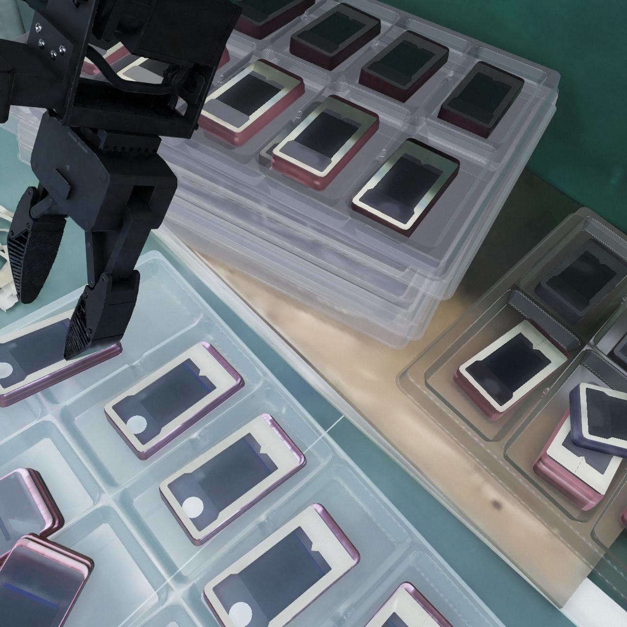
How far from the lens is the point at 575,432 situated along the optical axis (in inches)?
18.32

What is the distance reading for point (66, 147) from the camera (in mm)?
362

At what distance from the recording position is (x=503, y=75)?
583 mm

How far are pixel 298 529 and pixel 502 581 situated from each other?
160 millimetres

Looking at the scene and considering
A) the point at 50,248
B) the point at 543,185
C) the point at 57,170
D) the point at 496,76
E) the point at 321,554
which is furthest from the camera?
the point at 543,185

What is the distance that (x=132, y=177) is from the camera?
1.171ft

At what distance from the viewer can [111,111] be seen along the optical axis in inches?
13.23

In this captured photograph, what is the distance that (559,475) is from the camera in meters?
0.455

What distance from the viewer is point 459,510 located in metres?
0.456

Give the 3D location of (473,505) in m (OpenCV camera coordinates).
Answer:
(0.126, 0.151, 0.456)

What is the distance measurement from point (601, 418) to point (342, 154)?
302 millimetres

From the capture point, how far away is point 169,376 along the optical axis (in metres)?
0.478

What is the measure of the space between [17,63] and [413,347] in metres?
0.377

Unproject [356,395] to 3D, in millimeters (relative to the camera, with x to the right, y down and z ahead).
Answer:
(37, 70, 499)

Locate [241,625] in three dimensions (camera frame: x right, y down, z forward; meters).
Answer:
(-0.047, 0.204, 0.380)

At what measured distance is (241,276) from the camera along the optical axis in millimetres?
557

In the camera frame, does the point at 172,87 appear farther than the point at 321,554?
No

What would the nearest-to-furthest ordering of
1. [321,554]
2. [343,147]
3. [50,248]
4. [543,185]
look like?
[321,554] < [50,248] < [343,147] < [543,185]

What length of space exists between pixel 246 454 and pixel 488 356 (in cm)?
22.5

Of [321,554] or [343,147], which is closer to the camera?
[321,554]

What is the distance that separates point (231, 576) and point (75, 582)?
0.333 ft

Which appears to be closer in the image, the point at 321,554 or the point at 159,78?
the point at 321,554

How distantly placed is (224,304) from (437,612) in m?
0.311
